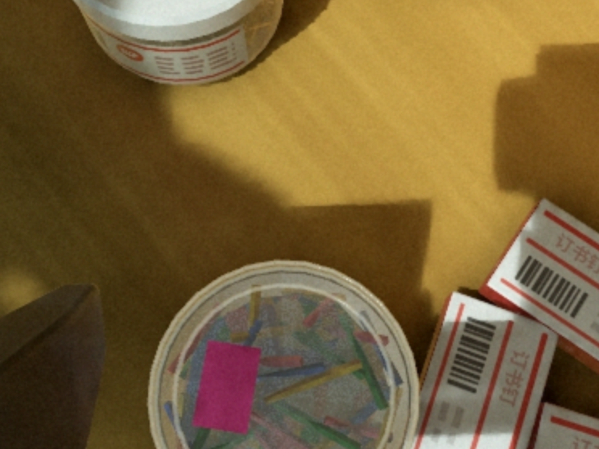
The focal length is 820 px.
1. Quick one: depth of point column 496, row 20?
23 centimeters
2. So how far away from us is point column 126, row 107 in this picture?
23 centimeters
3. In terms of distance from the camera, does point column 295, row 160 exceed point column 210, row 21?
yep
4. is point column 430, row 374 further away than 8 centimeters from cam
yep
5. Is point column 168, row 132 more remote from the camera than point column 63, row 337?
yep
